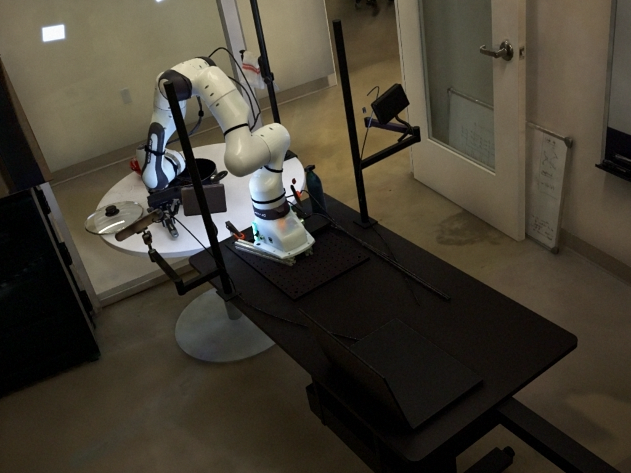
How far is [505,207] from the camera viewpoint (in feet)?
11.657

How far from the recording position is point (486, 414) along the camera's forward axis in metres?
1.735

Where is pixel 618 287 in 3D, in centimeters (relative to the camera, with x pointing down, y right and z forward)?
(23.2, 136.5, 317.4)

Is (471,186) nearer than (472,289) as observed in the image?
No

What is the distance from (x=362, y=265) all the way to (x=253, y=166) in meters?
0.478

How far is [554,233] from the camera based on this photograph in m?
3.412

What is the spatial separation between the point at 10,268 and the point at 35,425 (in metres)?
0.690

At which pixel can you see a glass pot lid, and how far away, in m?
[108,223], 2.864 m

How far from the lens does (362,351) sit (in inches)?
76.34

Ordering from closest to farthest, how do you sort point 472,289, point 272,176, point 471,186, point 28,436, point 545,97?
point 472,289 < point 272,176 < point 28,436 < point 545,97 < point 471,186

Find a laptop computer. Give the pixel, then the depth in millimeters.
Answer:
(375, 367), 1880 millimeters

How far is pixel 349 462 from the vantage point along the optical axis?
102.98 inches

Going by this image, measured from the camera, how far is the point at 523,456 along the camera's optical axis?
2518mm

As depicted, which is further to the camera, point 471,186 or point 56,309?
point 471,186

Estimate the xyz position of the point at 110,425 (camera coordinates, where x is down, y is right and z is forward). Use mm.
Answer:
(796, -861, 2965)

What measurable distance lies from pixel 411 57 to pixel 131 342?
81.55 inches

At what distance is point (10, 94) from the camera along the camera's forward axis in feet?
8.727

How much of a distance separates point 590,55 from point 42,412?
9.108ft

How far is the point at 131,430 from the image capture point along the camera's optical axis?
9.598 feet
